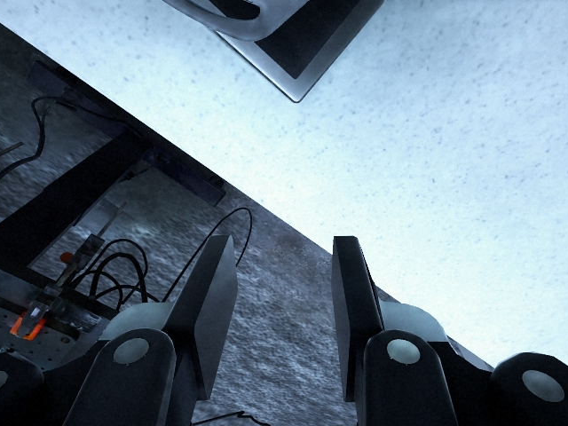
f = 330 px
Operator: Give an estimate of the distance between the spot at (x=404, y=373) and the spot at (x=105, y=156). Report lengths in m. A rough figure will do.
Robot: 0.93 metres
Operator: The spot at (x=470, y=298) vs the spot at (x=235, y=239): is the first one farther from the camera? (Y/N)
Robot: N
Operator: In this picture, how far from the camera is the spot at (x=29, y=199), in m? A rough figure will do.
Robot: Looks like 1.21 metres.
